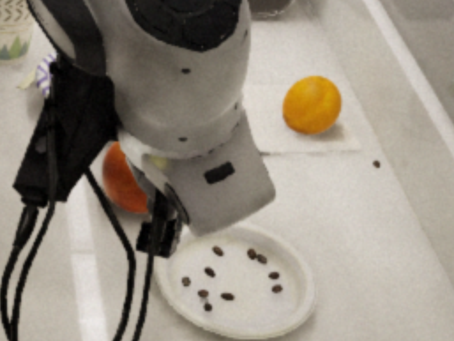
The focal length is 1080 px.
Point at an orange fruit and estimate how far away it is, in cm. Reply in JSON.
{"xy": [304, 110], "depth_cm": 118.6}
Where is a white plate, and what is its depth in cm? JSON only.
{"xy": [260, 311], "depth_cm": 98.2}
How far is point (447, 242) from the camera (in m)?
1.06
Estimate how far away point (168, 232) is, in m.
0.83
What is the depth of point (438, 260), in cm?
107.5
